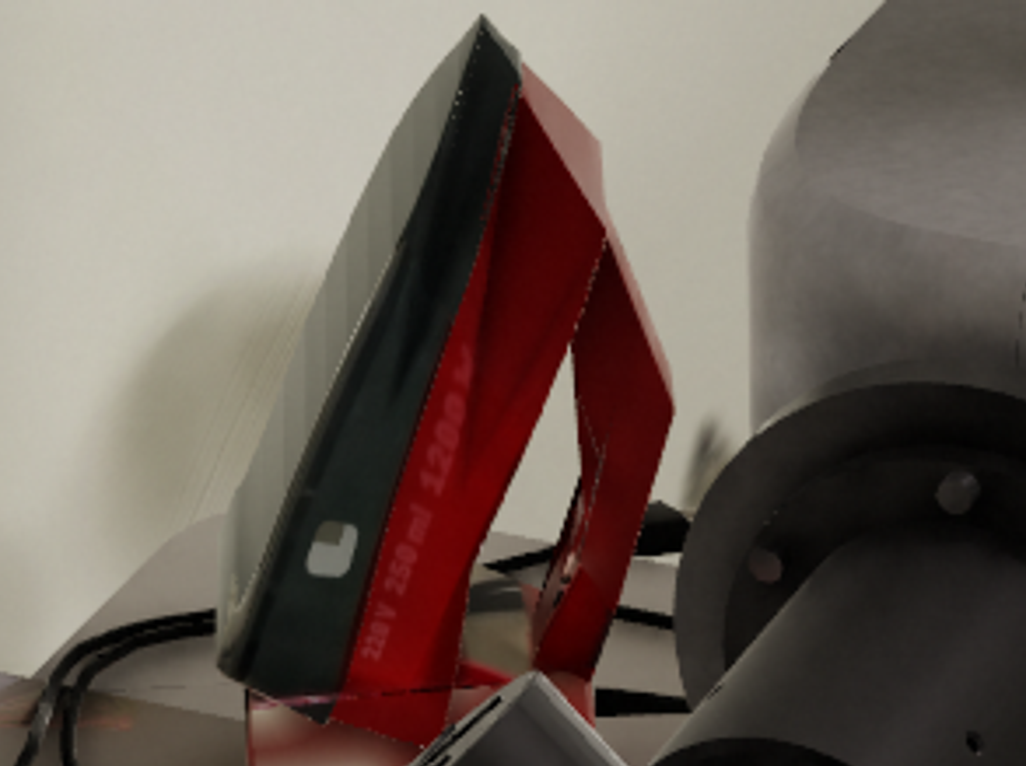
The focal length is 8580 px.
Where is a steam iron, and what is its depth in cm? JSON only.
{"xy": [442, 438], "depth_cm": 319.3}
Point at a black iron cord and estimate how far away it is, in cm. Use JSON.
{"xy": [194, 624], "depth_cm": 344.5}
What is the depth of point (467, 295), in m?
3.16
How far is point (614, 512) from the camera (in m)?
3.25
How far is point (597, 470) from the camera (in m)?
3.24
